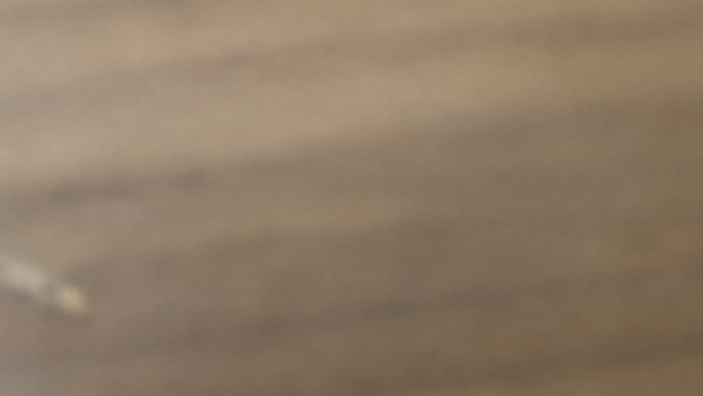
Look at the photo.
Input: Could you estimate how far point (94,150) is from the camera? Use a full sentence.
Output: The depth at point (94,150) is 188 mm.
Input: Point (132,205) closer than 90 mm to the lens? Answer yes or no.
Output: no
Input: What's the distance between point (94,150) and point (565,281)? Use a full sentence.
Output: A string stretched from point (94,150) to point (565,281) would measure 49 mm.
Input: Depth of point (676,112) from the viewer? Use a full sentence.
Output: Measured from the camera, point (676,112) is 196 mm away.
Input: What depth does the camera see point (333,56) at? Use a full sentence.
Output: Seen from the camera, point (333,56) lies at a depth of 191 mm.
